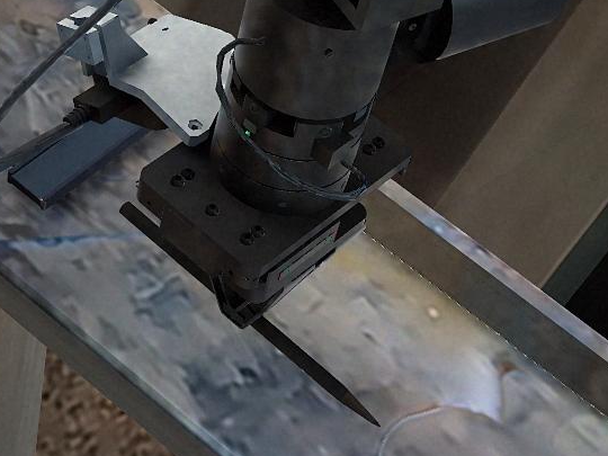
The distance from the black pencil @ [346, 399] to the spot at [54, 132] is 17.0 centimetres.
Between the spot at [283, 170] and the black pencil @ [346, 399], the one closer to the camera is the spot at [283, 170].
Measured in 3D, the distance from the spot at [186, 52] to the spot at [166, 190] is 7.2 centimetres.
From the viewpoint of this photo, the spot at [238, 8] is 133.8 centimetres away.
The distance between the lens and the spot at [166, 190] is 75.4 centimetres.
